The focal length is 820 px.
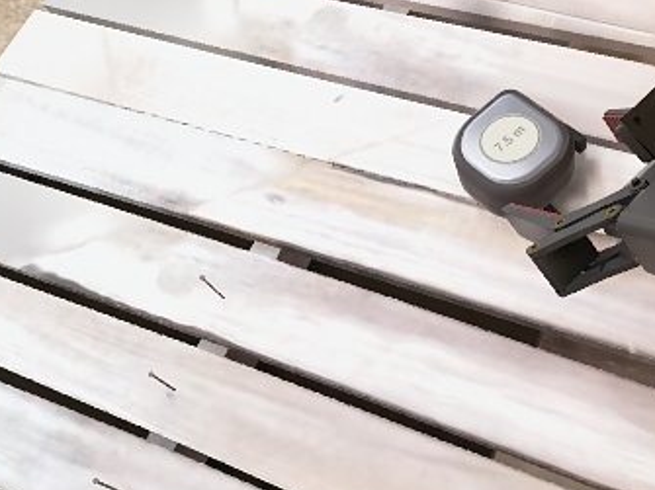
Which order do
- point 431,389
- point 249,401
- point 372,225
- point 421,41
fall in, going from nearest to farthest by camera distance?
point 431,389 → point 249,401 → point 372,225 → point 421,41

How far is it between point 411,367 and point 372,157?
0.176 m

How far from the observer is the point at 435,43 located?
671mm

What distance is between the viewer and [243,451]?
1.844 ft

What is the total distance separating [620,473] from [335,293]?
0.233m

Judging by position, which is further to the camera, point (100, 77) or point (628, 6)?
point (100, 77)

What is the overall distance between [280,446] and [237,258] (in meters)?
0.153

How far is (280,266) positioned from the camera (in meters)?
0.622

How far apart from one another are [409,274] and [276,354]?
0.110m

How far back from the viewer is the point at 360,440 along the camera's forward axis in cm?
53.9

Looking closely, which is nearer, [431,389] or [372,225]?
[431,389]

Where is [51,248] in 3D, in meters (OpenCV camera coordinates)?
(-0.217, 0.004, 0.696)

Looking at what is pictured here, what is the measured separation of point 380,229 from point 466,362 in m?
0.126

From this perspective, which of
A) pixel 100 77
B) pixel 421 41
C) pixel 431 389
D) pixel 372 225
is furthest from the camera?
pixel 100 77

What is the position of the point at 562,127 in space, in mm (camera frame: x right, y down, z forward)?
(161, -81, 550)

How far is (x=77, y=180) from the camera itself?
72.3 cm

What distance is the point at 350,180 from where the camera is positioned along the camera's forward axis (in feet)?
2.098

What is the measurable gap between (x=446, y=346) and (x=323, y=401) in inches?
3.59

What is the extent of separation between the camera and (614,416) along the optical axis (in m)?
0.494

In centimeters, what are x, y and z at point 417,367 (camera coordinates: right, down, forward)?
(6.1, 8.3, 55.1)

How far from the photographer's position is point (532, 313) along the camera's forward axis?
0.544 m

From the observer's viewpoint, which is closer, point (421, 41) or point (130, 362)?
point (130, 362)

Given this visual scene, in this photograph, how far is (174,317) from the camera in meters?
0.630
